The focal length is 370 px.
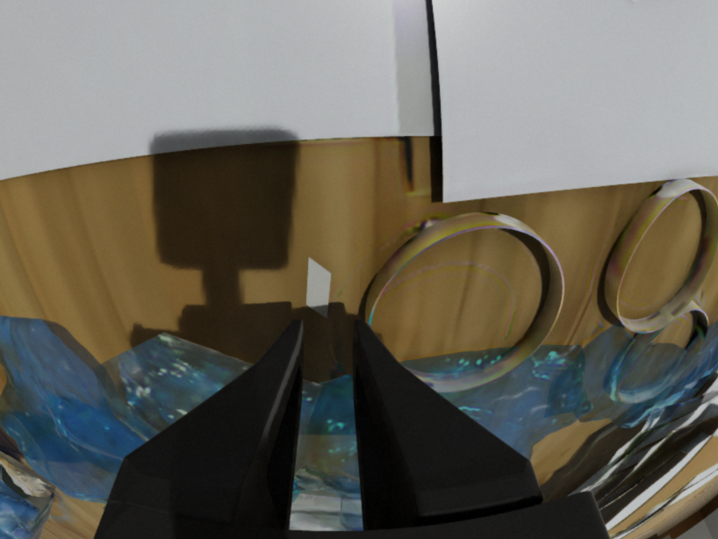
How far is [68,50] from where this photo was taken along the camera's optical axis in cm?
7.5

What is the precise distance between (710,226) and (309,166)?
7.83 inches

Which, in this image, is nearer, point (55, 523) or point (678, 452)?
point (678, 452)

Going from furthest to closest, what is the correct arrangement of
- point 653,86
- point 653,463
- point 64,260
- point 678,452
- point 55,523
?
1. point 55,523
2. point 653,463
3. point 678,452
4. point 64,260
5. point 653,86

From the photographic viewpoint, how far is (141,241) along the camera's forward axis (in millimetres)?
116

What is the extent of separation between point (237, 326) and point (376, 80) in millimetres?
103

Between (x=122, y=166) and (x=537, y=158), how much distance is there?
136mm

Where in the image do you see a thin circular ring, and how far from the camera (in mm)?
(617,262), 131 mm

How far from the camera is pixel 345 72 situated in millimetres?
92

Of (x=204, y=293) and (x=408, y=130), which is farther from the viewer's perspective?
(x=204, y=293)

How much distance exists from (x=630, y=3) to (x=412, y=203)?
0.359 feet

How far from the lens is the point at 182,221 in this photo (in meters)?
0.114

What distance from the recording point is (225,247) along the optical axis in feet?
0.395

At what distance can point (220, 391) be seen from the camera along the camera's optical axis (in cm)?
6.5

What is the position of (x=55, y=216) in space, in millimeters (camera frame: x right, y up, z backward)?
(-116, 19, -107)

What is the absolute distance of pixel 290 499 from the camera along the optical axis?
0.285 ft

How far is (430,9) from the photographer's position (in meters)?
0.084

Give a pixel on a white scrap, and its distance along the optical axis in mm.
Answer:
(315, 285), 129 mm

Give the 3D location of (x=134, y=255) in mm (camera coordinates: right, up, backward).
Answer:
(-82, 4, -119)
